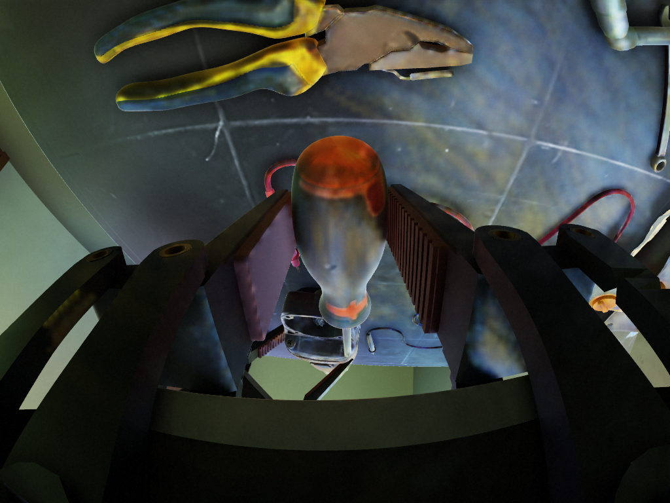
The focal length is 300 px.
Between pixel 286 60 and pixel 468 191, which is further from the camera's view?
pixel 468 191

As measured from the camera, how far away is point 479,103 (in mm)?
129

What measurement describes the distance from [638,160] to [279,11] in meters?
0.24

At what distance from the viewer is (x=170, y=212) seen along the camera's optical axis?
23.0 cm

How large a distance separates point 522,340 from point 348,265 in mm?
85

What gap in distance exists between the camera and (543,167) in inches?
6.08

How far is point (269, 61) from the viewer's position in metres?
0.11

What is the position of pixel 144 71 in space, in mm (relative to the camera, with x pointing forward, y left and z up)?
(123, 107, 101)

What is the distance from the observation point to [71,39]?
3.73 inches

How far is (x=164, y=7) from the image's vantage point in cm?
8.4

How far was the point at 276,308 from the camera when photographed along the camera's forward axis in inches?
15.01

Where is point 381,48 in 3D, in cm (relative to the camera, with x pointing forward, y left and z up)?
(10.4, -1.9, 8.5)

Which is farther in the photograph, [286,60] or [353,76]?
[353,76]

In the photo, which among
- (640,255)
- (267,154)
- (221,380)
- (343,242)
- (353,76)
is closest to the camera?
(221,380)

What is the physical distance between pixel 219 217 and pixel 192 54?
5.40 inches

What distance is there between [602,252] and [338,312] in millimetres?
132

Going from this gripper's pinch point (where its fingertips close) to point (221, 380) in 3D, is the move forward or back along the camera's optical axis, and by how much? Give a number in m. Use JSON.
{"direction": "back", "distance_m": 0.073}

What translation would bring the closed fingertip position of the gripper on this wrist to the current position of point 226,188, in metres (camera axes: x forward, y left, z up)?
(0.079, 0.081, 0.030)

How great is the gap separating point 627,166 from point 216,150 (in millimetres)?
284

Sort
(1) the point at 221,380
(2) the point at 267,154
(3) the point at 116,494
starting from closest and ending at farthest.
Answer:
(3) the point at 116,494 → (1) the point at 221,380 → (2) the point at 267,154

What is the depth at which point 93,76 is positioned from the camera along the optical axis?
0.393 feet

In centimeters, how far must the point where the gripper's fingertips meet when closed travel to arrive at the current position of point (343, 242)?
2.7

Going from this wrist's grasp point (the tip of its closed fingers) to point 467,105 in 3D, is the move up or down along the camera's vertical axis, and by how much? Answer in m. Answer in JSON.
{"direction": "up", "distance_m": 0.060}

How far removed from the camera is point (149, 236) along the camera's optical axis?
0.27 m

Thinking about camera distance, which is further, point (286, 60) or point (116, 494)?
point (286, 60)

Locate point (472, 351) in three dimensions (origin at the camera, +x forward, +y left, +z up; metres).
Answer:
(0.047, -0.024, -0.018)

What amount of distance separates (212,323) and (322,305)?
121 millimetres
